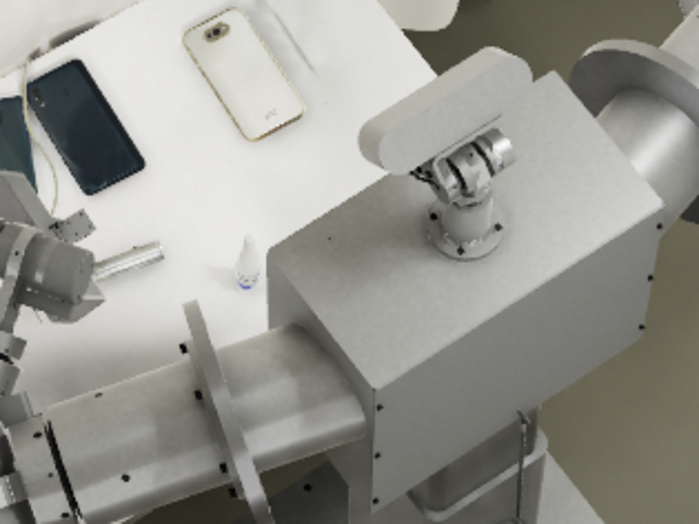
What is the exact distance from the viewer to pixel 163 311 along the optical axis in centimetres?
448.9

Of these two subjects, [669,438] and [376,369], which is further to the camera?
[669,438]

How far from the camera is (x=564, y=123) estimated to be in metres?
3.72

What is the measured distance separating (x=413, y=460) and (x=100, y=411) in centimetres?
32.0

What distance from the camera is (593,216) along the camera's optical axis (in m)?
3.68

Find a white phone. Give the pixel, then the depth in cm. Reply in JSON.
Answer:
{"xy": [238, 81], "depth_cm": 460.4}

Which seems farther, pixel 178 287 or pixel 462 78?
pixel 178 287

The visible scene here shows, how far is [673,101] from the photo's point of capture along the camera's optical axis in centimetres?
379.6

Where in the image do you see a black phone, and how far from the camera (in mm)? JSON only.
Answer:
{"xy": [76, 118], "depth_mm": 4579}

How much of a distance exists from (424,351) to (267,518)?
0.21 meters

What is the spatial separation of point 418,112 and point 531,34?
1.99 metres

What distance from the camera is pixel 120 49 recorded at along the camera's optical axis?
463.0 cm

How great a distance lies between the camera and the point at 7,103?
4585 mm

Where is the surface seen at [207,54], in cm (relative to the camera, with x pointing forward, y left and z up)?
(461.8, 16.1, 23.5)

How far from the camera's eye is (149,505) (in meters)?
3.70

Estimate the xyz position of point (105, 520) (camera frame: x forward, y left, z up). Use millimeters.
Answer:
(3699, 221, -234)

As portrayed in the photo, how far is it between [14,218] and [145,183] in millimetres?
328

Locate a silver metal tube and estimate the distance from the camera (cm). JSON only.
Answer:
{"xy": [143, 256], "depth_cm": 449.6}

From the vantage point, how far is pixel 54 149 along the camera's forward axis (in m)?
4.57

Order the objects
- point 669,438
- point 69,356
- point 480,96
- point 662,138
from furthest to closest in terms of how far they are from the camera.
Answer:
point 669,438
point 69,356
point 662,138
point 480,96
